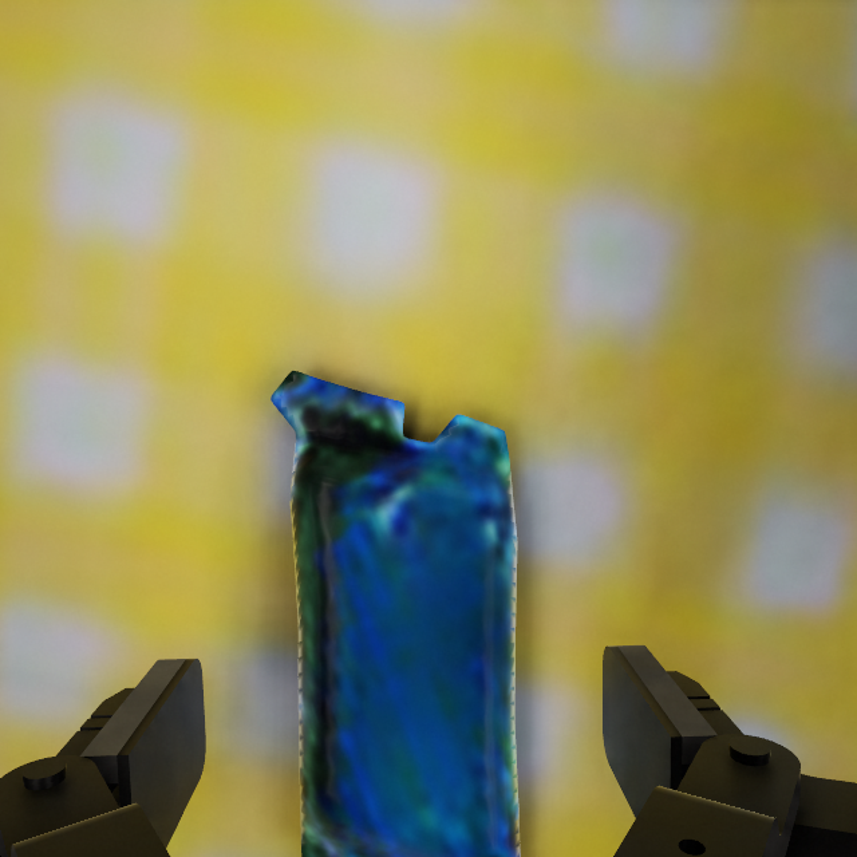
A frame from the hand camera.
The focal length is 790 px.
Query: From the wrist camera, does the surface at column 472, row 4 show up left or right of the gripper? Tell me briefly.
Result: Right, judging by the image.
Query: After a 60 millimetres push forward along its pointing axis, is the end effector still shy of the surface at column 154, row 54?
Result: no
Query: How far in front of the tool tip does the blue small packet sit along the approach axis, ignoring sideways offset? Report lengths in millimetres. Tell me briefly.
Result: 7 millimetres more.
